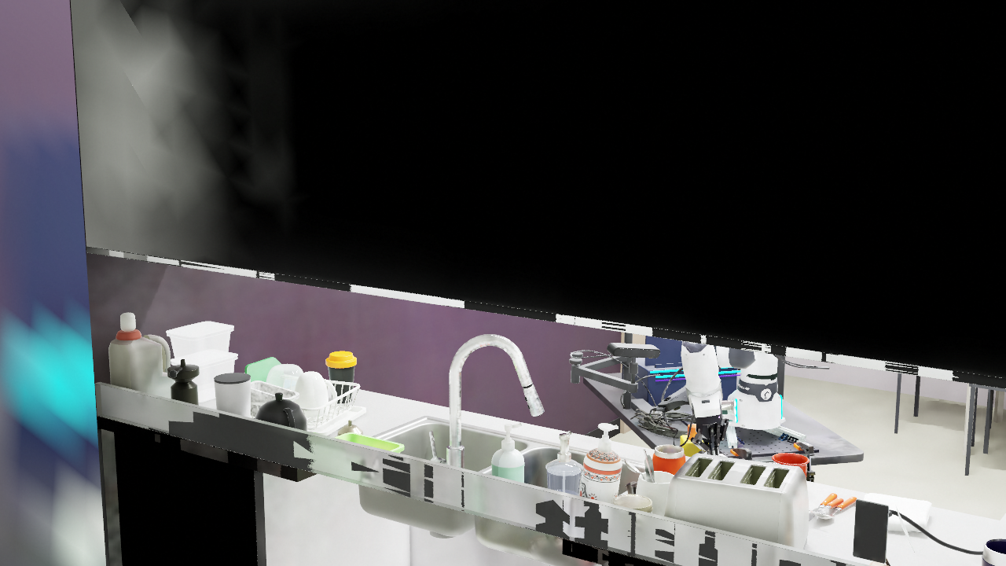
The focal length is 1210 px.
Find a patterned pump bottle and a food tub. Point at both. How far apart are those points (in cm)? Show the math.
Patterned pump bottle: pixel (594, 475), depth ≈ 270.8 cm
Food tub: pixel (188, 340), depth ≈ 373.0 cm
Offset across the image ≈ 120.1 cm
Depth offset = 373.0 − 270.8 = 102.2 cm
Distance = √(offset across the image² + depth offset²) = √(120.1² + 102.2²) = 157.7 cm
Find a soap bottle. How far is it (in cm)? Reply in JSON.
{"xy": [507, 467], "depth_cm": 290.5}
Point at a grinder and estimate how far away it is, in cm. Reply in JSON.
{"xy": [181, 391], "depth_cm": 355.0}
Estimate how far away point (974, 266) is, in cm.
213.3
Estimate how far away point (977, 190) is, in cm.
211.1
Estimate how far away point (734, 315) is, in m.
2.409
